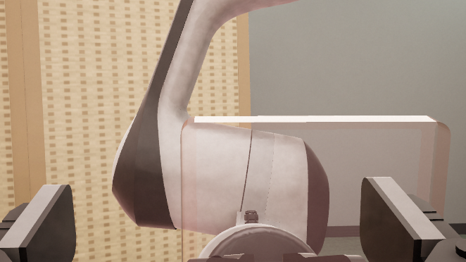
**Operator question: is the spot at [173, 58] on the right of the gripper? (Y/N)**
N

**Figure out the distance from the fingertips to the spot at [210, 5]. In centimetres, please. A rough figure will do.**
31cm from the fingertips.

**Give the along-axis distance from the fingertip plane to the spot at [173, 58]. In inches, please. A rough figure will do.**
12in from the fingertips.

